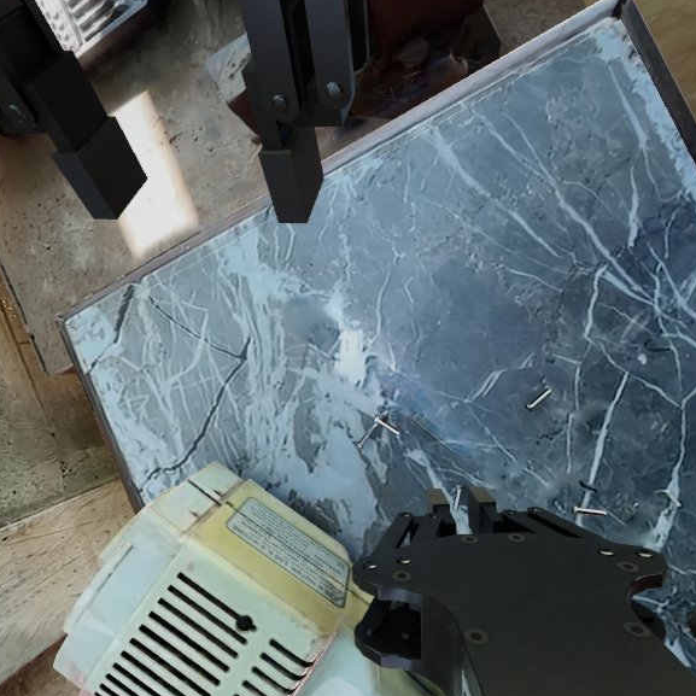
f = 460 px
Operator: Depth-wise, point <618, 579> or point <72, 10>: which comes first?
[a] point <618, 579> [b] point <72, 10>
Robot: [a]
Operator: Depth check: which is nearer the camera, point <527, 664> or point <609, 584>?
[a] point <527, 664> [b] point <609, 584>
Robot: [a]
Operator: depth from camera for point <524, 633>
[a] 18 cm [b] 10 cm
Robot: [b]
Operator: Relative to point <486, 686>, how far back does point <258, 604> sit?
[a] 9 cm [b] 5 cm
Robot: [a]
